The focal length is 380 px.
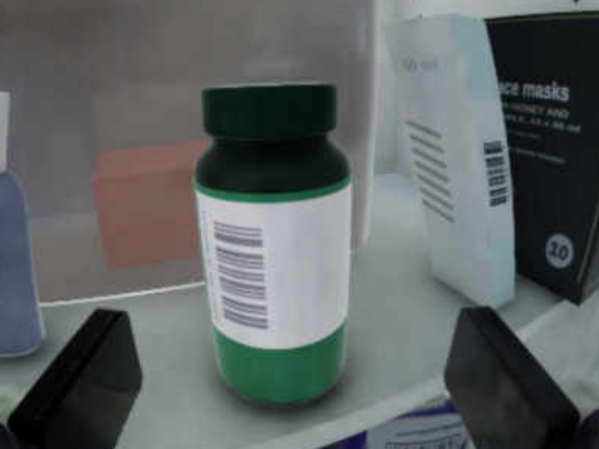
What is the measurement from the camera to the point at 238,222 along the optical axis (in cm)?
9.8

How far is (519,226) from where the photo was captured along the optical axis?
197mm

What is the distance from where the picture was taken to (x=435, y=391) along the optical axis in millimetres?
141

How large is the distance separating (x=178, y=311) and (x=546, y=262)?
198 millimetres

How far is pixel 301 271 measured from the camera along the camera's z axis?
10.4cm

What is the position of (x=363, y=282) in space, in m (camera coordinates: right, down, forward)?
(0.036, 0.033, 0.210)

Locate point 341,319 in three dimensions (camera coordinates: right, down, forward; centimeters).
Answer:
(1.4, 3.1, 12.2)

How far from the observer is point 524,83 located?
183mm

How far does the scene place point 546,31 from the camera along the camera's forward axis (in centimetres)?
16.1

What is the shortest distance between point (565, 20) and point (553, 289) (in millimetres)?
147

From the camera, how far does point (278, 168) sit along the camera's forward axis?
0.094 metres

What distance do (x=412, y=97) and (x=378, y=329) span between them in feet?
0.350

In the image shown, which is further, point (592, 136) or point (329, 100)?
point (592, 136)

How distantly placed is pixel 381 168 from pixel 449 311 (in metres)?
0.273

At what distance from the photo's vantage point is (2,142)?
10.9 cm

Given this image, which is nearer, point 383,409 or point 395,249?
point 383,409

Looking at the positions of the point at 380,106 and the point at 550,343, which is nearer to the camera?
the point at 550,343
